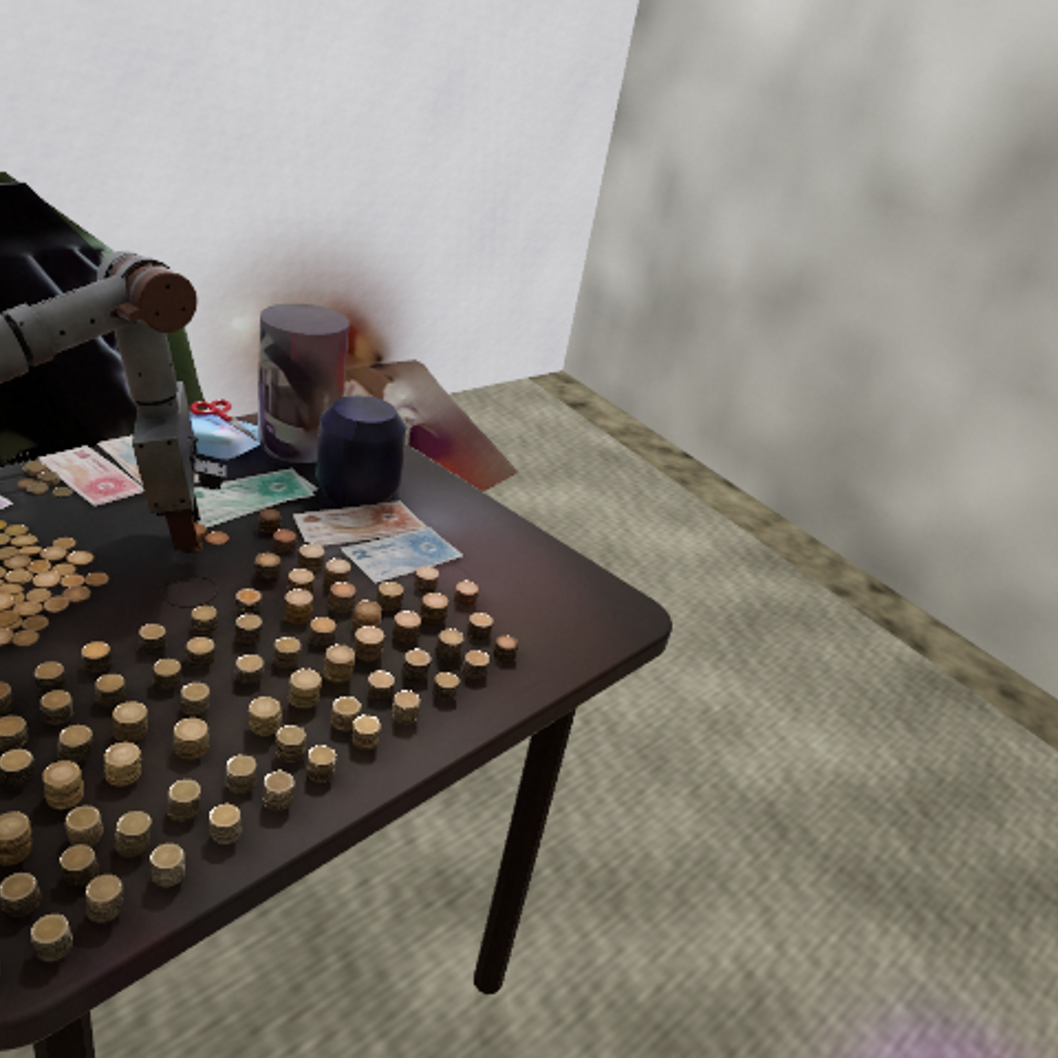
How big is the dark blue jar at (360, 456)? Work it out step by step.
True size ≈ 14.3 cm
Endpoints: (355, 506), (366, 397)
Size in the image = √((366 - 355)² + (506 - 397)²) = 110 px
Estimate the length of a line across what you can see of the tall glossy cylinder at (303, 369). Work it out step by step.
True size ≈ 21.3 cm
Endpoints: (303, 304), (303, 462)
Size in the image = 462 - 304 = 158 px
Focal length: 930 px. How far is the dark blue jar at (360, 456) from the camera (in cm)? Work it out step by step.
Depth = focal length × true size / size in the image = 930 × 14.3 / 110 = 120.9 cm
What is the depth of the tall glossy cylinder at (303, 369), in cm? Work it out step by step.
Depth = focal length × true size / size in the image = 930 × 21.3 / 158 = 125.4 cm
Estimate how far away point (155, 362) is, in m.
0.94
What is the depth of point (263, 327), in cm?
120.8
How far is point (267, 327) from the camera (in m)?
1.20
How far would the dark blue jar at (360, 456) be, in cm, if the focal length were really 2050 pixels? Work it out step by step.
Depth = focal length × true size / size in the image = 2050 × 14.3 / 110 = 266.5 cm
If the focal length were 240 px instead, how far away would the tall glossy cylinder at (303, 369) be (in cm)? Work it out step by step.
Depth = focal length × true size / size in the image = 240 × 21.3 / 158 = 32.4 cm
